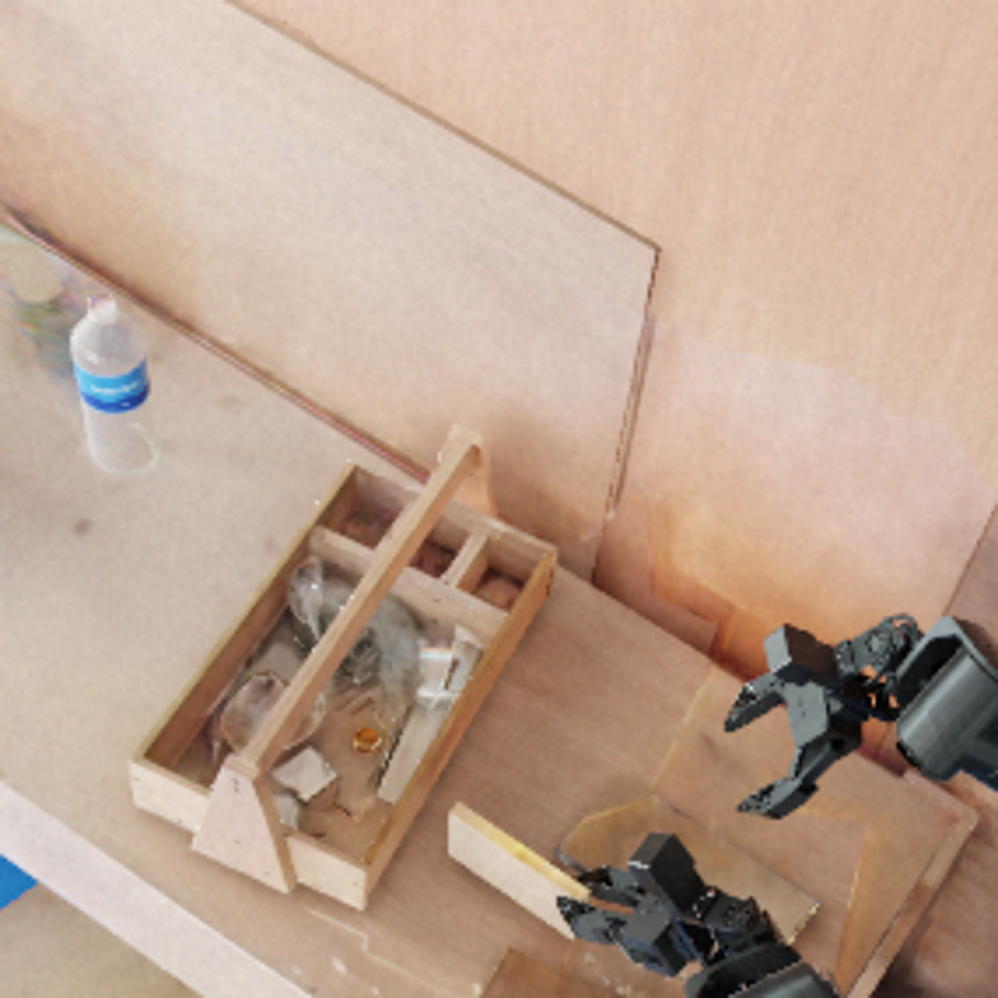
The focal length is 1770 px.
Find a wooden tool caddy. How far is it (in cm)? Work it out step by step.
Location: (236, 817)
Opposite edges: (228, 866), (482, 434)
Size in the image = √((482 − 228)² + (866 − 434)²) = 501 px
Physical size ≈ 54.3 cm
Depth = focal length × physical size / size in the image = 1770 × 54.3 / 501 = 191.8 cm
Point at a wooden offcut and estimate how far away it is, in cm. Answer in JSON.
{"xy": [537, 880], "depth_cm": 180.1}
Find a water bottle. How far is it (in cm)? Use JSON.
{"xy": [120, 397], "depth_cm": 200.0}
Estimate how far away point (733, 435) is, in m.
1.864
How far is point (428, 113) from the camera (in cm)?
178.3
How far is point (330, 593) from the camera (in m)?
2.018
